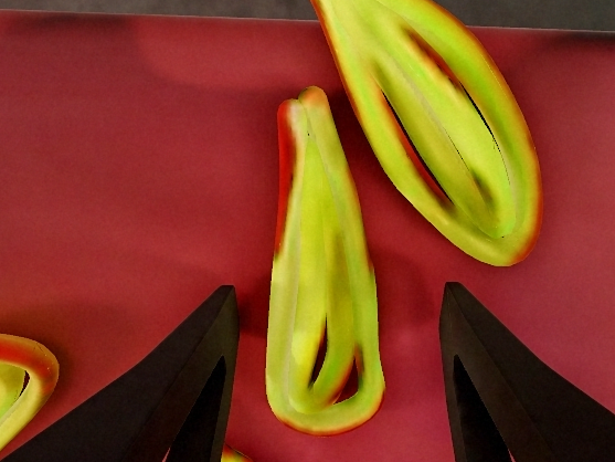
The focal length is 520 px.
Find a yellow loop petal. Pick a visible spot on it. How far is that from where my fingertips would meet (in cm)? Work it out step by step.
Where the fingertips would meet: pixel (338, 305), depth ≈ 11.4 cm
Yellow loop petal: pixel (317, 281), depth ≈ 10.2 cm
Forward = object depth − fingertip depth = 10.2 − 11.4 = -1.2 cm
Right of the fingertips ≈ -0.4 cm
Down from the fingertips ≈ -0.7 cm
Total distance = √(forward² + right² + down²) = √((-1.2)² + (-0.4)² + (-0.7)²) = 1.4 cm
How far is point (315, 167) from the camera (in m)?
0.100
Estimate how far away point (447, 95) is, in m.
0.092
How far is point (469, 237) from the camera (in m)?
0.102
